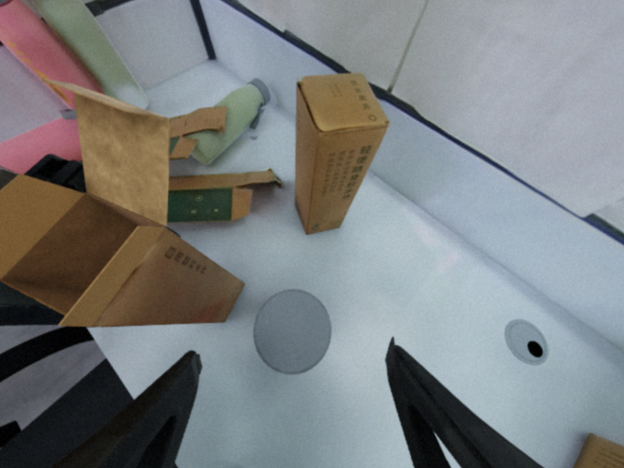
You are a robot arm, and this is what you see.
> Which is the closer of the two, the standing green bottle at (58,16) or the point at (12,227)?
The point at (12,227).
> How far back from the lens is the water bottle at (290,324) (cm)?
Around 11.6 centimeters.
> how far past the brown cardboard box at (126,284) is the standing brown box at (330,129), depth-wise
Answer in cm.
Around 5.4 centimeters.
